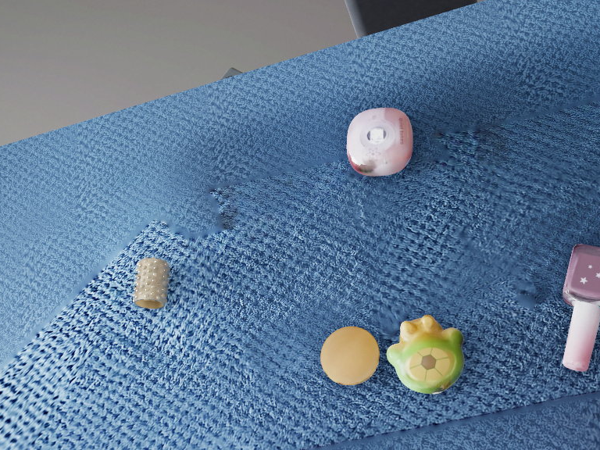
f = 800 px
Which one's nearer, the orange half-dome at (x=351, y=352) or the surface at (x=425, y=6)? orange half-dome at (x=351, y=352)
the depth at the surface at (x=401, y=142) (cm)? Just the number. 58.3
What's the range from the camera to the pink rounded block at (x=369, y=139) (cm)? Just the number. 59.0
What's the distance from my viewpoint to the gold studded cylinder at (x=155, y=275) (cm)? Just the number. 59.5
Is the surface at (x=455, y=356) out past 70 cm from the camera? no
